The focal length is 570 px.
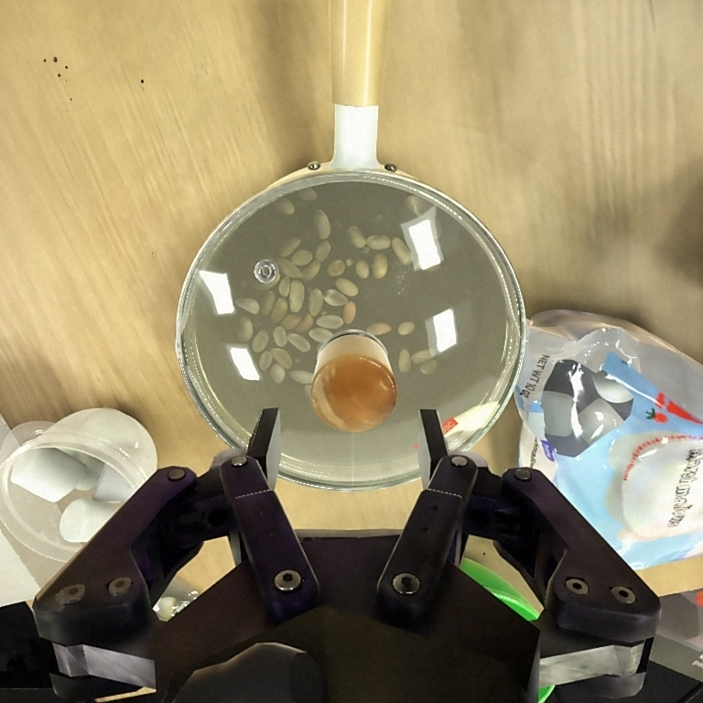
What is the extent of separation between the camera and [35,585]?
378mm

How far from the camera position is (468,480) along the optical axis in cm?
16.6

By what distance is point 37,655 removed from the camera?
5.056ft

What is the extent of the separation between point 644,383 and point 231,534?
0.233 m

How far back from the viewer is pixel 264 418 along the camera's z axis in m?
0.207

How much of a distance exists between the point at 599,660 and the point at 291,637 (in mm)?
77

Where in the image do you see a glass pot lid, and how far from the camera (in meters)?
[279, 326], 0.258 meters

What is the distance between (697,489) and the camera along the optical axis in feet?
1.044

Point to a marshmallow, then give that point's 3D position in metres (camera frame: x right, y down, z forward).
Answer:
(55, 475), at (-0.174, 0.073, 0.333)

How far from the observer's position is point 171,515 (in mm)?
168

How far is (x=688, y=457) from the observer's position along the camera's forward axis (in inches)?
11.79

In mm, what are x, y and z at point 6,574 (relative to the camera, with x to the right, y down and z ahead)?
(-228, 147, 374)

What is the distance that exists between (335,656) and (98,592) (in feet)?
0.226

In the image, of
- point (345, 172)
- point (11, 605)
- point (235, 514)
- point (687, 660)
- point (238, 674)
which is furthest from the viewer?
point (11, 605)

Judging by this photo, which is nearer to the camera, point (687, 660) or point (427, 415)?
point (427, 415)

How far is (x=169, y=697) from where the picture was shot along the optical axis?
92mm

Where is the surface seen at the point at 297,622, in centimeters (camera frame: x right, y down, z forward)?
(-0.9, 4.4, 9.2)

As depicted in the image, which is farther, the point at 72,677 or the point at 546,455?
the point at 546,455

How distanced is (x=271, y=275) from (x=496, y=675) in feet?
0.620
